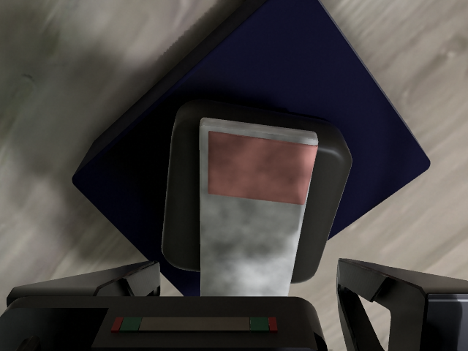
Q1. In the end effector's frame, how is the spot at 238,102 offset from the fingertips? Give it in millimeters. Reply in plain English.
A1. The TCP reaches the spot at 238,102 after a tool-frame translation of 4 mm to the left, 59 mm up and 69 mm forward.

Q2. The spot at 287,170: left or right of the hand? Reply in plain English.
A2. With the gripper as reference, the spot at 287,170 sits to the right.

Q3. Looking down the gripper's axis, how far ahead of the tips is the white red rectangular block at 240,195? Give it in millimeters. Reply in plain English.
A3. The approach depth from the fingertips to the white red rectangular block at 240,195 is about 39 mm.

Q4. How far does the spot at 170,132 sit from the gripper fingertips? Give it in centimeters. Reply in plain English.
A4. The gap between the jaw tips and the spot at 170,132 is about 9.4 cm.

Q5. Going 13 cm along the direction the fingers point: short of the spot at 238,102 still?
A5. Nope

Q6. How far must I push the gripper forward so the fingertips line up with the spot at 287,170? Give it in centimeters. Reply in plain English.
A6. Along the gripper's pointing direction, the spot at 287,170 lies ahead of the fingertips by 3.5 cm.

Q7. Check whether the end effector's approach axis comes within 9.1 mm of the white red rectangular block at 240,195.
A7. Nope

